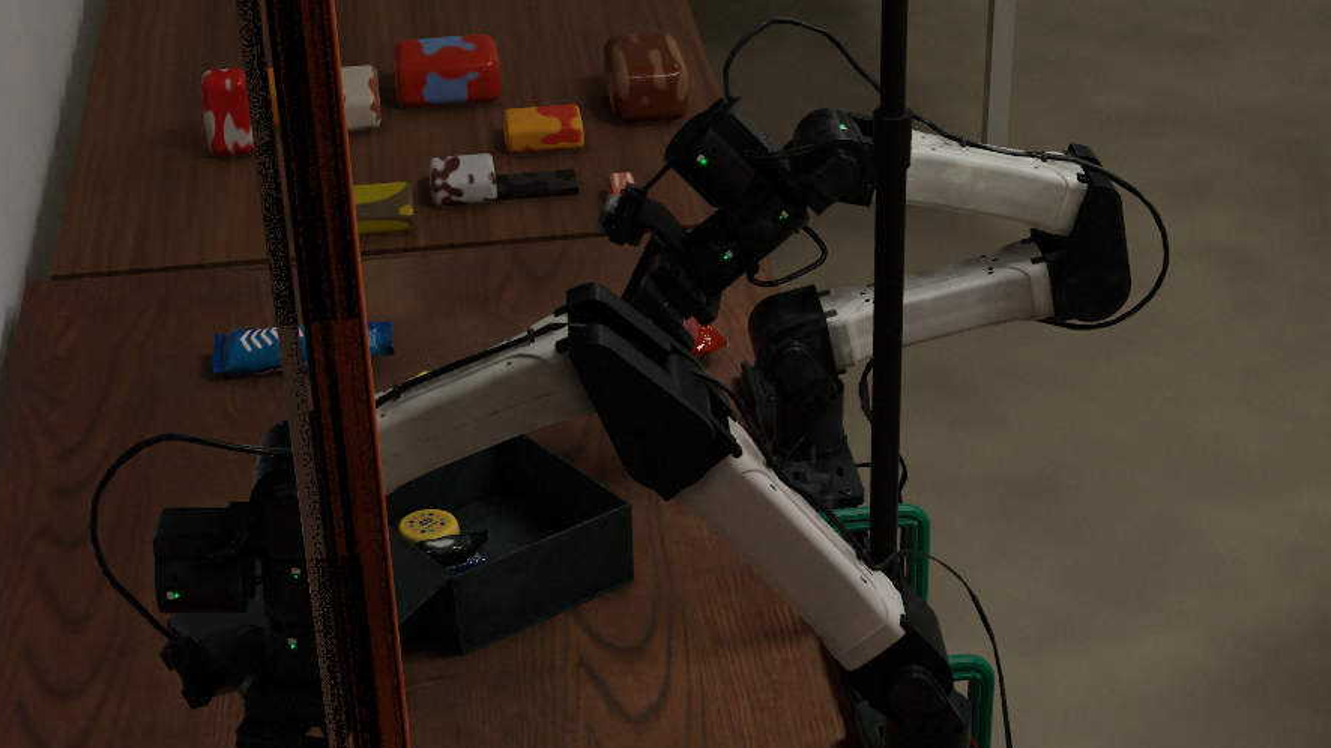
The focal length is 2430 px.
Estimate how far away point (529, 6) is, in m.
3.270
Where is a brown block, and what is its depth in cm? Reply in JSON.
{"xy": [642, 63], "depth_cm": 289.1}
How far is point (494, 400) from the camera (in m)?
1.587
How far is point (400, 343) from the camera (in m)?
2.485
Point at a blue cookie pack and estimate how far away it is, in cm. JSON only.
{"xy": [253, 347], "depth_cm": 242.3}
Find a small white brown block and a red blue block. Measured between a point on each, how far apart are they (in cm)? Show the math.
Small white brown block: pixel (458, 188), depth ≈ 273.0 cm
Red blue block: pixel (455, 71), depth ≈ 295.9 cm
Offset in the image plane ≈ 18.9 cm
Depth offset = 295.9 - 273.0 = 22.9 cm
Straight-line distance = sqrt(offset in the image plane^2 + depth offset^2) = sqrt(18.9^2 + 22.9^2) = 29.7 cm
